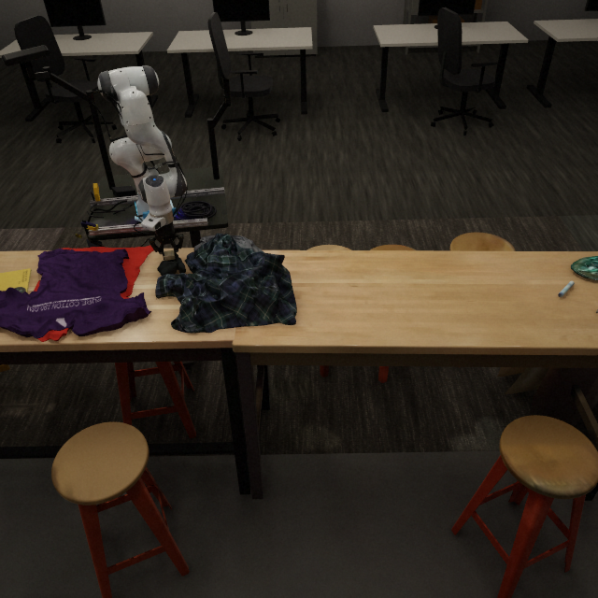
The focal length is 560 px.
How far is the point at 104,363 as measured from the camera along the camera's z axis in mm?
3303

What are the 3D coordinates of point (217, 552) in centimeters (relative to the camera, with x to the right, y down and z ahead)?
(-35.2, 109.2, 240.4)

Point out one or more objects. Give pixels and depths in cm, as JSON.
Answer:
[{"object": "stool", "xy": [177, 397], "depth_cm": 270.8}]

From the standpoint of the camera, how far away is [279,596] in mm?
2257

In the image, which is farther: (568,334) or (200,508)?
(200,508)

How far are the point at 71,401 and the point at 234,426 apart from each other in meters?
1.270

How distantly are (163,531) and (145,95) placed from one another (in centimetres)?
163.4

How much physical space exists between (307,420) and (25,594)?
1.456 metres

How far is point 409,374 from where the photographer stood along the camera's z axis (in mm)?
3173

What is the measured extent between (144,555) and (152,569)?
22.5cm

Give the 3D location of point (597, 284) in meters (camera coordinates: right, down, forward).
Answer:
(1.181, -0.057, 2.209)

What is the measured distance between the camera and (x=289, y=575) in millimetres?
2323

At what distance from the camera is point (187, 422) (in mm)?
2807

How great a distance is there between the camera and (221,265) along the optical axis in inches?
84.55

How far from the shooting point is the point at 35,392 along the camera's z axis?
3141 mm

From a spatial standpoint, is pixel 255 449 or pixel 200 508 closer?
pixel 255 449

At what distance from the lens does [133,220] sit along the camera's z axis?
100.81 inches

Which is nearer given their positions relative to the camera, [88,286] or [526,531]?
[526,531]
